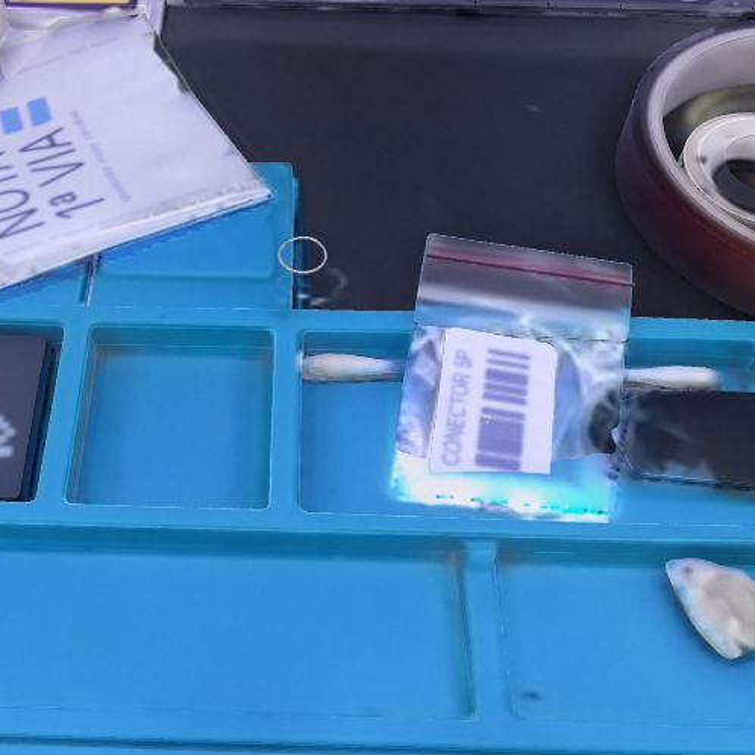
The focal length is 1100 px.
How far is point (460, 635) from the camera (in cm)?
19.1
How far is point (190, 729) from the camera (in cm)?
17.7
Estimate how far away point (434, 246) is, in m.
0.221
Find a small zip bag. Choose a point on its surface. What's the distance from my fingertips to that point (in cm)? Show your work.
Where the fingertips would meet: pixel (259, 608), depth ≈ 8.4 cm
Small zip bag: pixel (479, 381), depth ≈ 21.4 cm
Forward = object depth - fingertip depth = 21.4 - 8.4 = 13.0 cm
Right of the fingertips ≈ 4.0 cm
Down from the fingertips ≈ -2.4 cm
Total distance = sqrt(forward^2 + right^2 + down^2) = sqrt(13.0^2 + 4.0^2 + (-2.4)^2) = 13.8 cm
